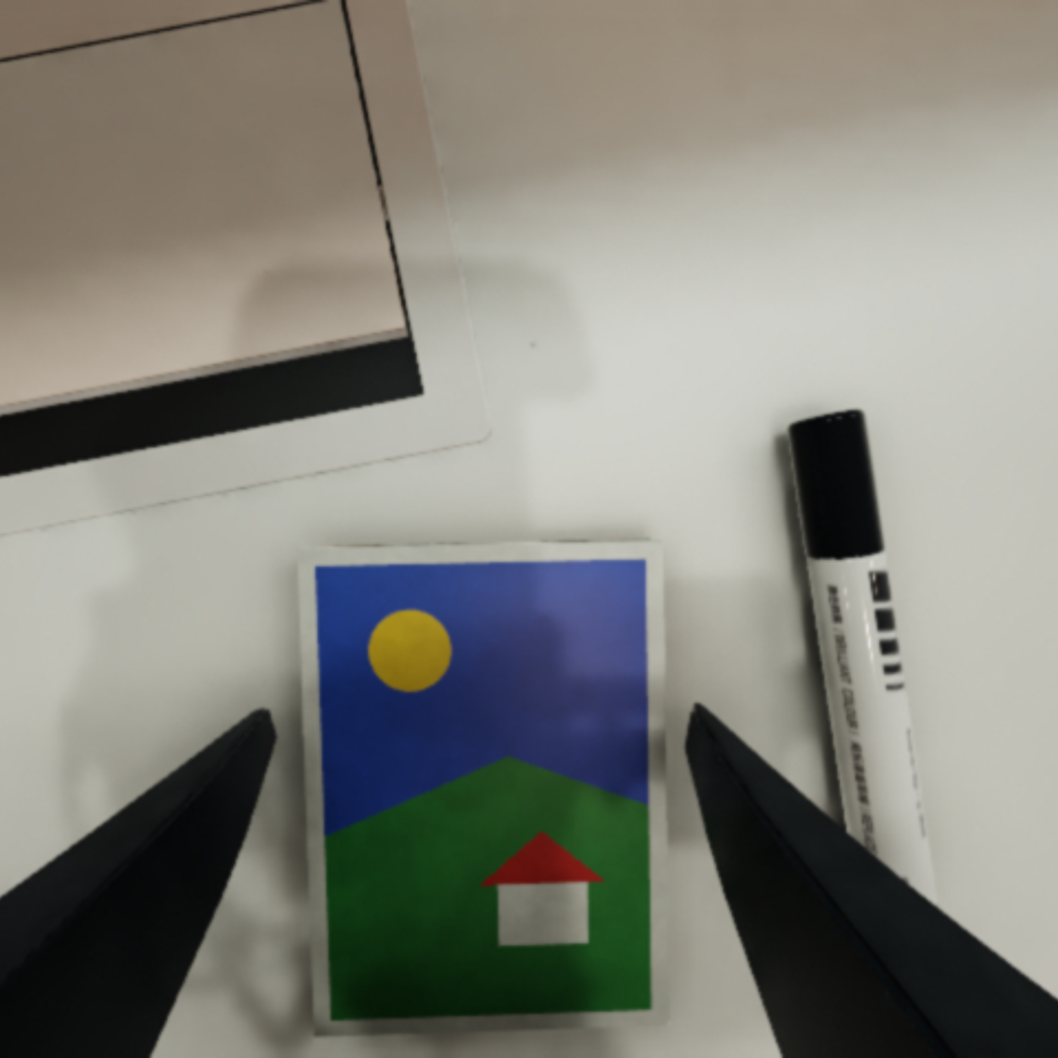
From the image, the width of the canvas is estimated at 8 centimeters.
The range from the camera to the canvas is 11 centimeters.
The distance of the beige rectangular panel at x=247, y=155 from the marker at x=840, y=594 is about 16 centimeters.
